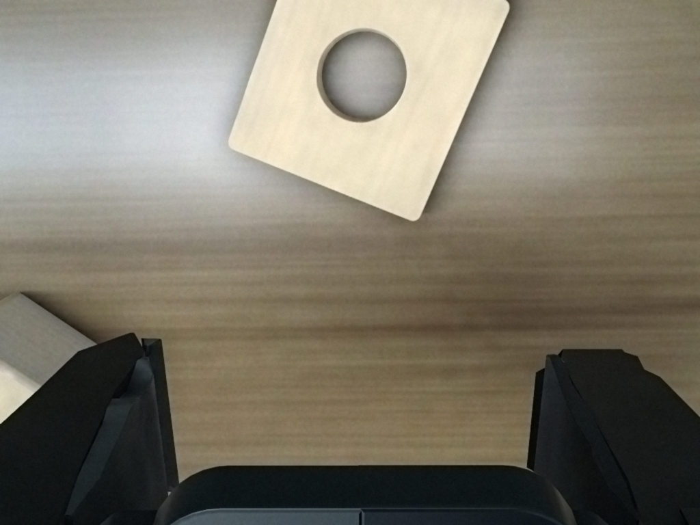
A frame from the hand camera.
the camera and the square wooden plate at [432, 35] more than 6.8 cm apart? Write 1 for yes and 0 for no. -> 1
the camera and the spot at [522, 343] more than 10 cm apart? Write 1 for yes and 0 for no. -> 1
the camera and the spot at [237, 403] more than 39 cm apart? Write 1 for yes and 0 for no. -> 0
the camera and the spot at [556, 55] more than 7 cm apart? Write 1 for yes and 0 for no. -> 1
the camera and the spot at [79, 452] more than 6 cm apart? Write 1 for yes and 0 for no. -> 1
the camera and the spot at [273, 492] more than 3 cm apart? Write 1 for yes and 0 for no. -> 1
